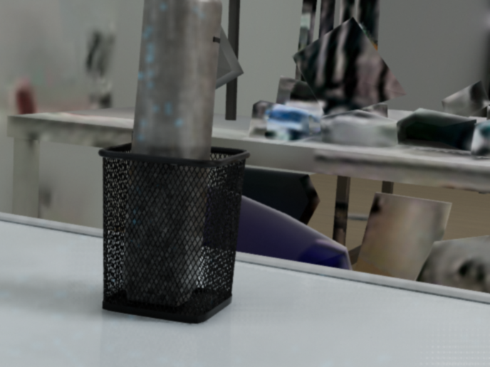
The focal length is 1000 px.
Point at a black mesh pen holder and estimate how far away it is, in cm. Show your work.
Location: (211, 301)
Endpoints: (167, 320), (174, 157)
Apparent span = √((174 - 167)² + (320 - 157)²) = 163 px
Real span ≈ 10.6 cm
Depth = focal length · real span / apparent span = 1000 · 10.6 / 163 = 65.0 cm
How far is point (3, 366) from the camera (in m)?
0.539
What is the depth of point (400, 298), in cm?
73.6
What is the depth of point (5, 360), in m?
0.549
